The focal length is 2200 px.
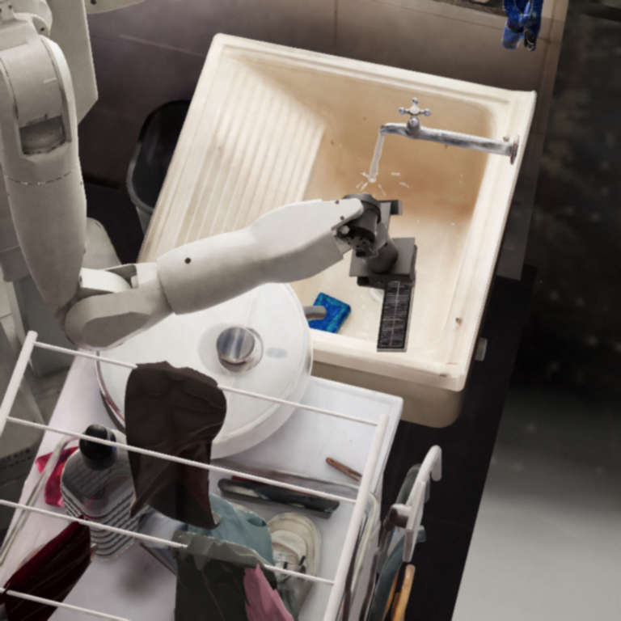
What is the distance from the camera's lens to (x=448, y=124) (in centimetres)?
395.1

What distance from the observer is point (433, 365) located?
3.630 meters

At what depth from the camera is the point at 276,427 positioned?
354.6 centimetres

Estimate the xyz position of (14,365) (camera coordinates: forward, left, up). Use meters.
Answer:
(4.170, 0.559, -0.103)

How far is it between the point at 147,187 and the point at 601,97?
0.936 metres

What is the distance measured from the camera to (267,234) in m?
3.396

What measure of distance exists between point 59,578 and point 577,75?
157.8 cm

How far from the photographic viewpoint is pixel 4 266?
3.862 metres

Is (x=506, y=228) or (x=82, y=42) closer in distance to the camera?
(x=82, y=42)

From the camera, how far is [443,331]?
12.035 feet

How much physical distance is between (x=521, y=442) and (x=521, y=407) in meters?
0.188

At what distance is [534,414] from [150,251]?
1.782 metres

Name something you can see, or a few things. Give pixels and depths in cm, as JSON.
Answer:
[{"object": "chrome wall tap", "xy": [475, 145], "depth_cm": 355.9}, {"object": "blue hose", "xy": [526, 15], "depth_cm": 349.7}]

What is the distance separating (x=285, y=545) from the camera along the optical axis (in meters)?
3.454

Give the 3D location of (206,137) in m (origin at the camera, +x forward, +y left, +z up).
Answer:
(3.875, 0.183, 0.304)

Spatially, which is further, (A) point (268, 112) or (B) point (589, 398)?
(B) point (589, 398)

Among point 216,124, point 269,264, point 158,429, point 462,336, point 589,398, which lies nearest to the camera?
point 158,429

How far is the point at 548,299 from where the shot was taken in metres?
4.814
